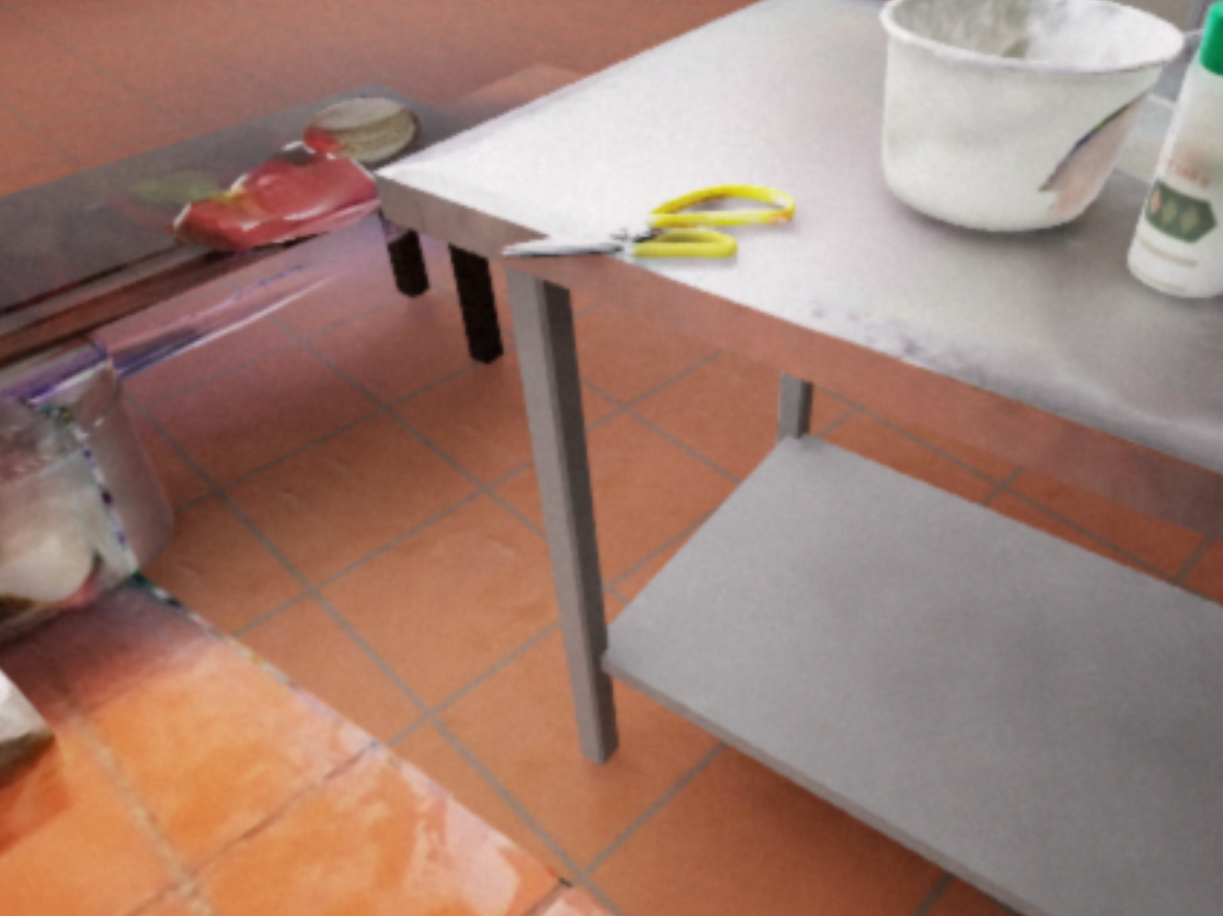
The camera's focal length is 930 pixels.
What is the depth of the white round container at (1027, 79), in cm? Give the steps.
Actual size ≈ 15.3 cm
Edges: (884, 108), (1142, 108)
Apparent size = 1142 - 884 = 258 px
Distance = focal length * actual size / apparent size = 930 * 15.3 / 258 = 55.2 cm
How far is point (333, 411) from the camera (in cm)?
165.2
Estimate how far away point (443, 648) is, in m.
1.274
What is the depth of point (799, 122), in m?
0.734
